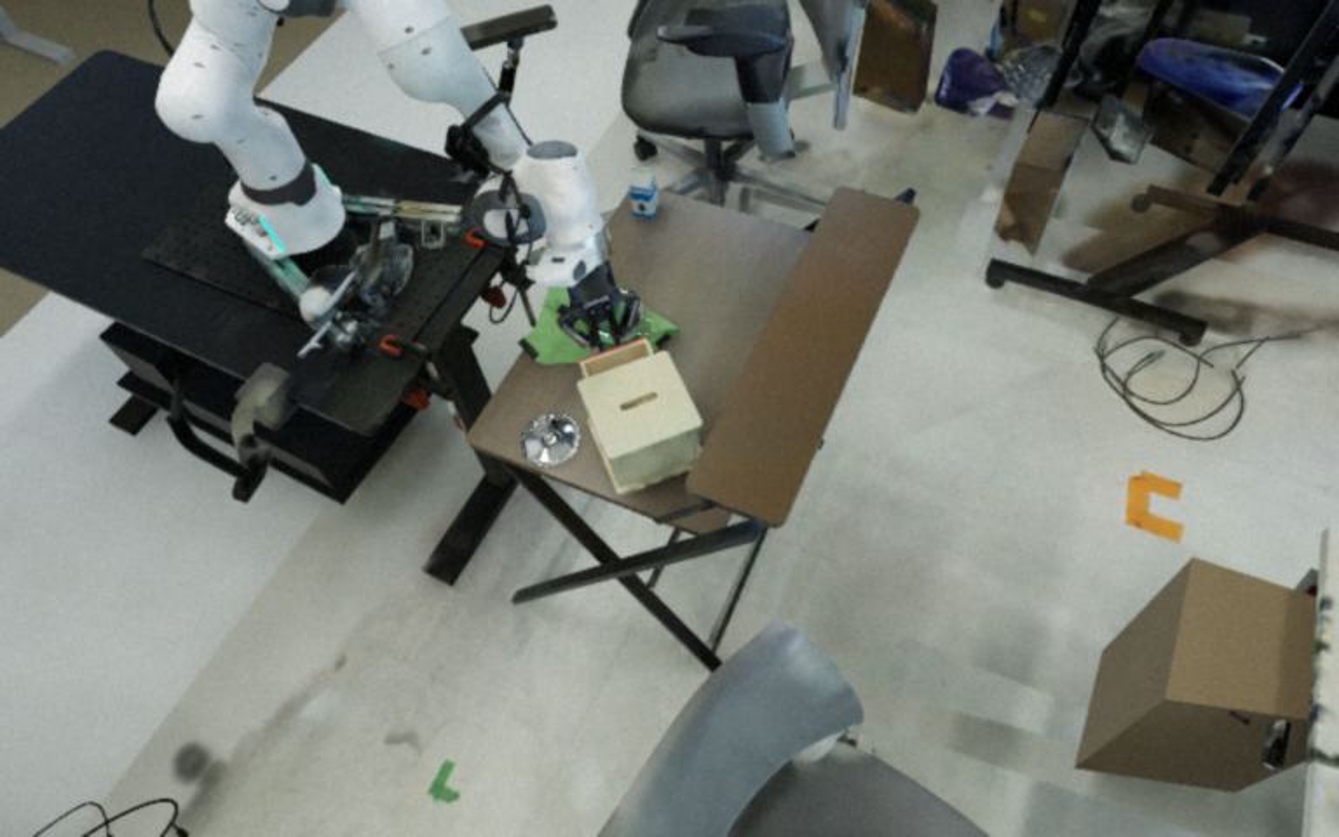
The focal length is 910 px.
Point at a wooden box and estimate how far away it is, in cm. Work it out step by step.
Pixel: (644, 417)
Edge pixels: (616, 347), (666, 479)
Apparent span = √((666 - 616)² + (479 - 347)²) = 141 px
Physical span ≈ 22.1 cm
Depth = focal length × physical span / apparent span = 910 × 22.1 / 141 = 142.6 cm
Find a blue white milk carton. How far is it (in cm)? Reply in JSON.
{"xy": [640, 185], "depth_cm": 164.1}
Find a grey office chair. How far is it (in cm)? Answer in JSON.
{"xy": [715, 98], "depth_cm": 215.8}
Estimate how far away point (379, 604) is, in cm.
210.4
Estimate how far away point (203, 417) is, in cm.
217.9
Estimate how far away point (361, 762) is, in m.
1.91
